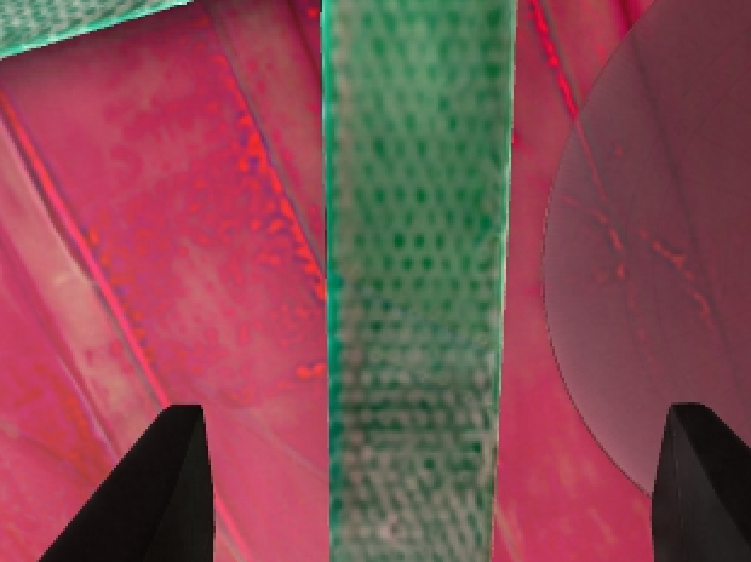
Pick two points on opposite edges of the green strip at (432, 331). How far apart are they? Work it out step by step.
Actual size ≈ 1.5 cm
Edges: (327, 331), (503, 331)
Apparent size = 503 − 327 = 176 px
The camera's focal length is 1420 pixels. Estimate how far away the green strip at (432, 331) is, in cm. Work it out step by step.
Distance = focal length × actual size / apparent size = 1420 × 1.5 / 176 = 12.1 cm
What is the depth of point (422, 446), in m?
0.125
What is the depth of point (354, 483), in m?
0.127
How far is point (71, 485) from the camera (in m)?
0.207
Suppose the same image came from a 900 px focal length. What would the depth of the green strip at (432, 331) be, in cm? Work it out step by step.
Distance = focal length × actual size / apparent size = 900 × 1.5 / 176 = 7.7 cm
